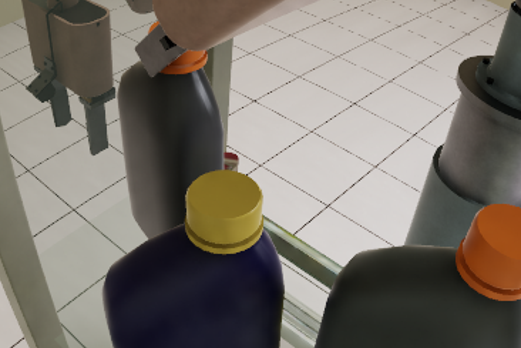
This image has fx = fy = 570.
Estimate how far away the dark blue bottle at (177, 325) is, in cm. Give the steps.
Physical size ≈ 11.2 cm
Endpoints: (111, 342), (283, 300)
Size in the image = √((283 - 111)² + (342 - 300)²) = 177 px
Depth = focal length · physical size / size in the image = 570 · 11.2 / 177 = 36.1 cm
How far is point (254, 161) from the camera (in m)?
2.044
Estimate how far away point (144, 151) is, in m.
0.450
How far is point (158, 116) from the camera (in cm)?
40.8
